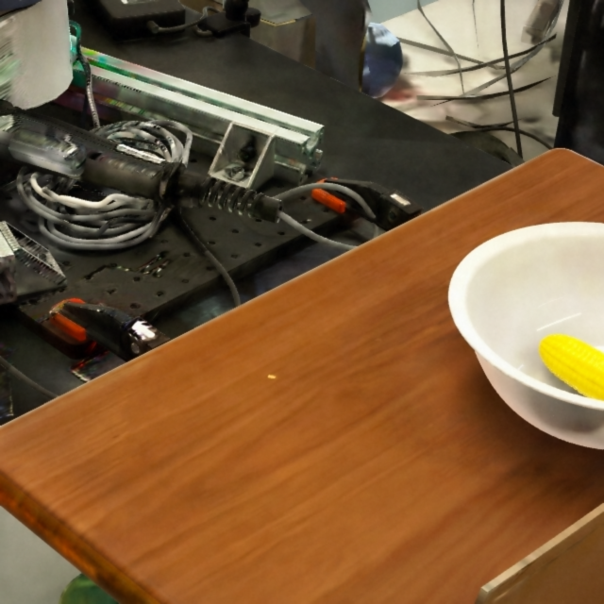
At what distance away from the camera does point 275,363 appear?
43.05 inches

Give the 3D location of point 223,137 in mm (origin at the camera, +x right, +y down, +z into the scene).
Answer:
(-65, -136, 1380)

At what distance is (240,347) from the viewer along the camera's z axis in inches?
43.53

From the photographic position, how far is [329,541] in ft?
3.136

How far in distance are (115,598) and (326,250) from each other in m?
0.435

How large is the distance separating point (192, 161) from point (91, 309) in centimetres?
26.7

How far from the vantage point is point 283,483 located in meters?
0.995

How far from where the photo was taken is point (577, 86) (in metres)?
2.714

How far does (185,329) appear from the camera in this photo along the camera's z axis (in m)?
1.197

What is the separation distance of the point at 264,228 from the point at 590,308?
0.283 m

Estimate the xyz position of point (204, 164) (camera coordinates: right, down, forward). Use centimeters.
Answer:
(-8.0, -11.3, 137.0)

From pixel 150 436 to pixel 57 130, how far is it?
34.7 centimetres

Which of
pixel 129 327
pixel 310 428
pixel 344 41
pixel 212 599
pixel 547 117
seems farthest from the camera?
pixel 547 117

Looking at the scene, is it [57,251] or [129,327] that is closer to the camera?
[129,327]

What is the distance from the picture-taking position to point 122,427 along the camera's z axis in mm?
1029

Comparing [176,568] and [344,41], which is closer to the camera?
[176,568]

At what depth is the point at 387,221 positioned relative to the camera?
4.214 feet
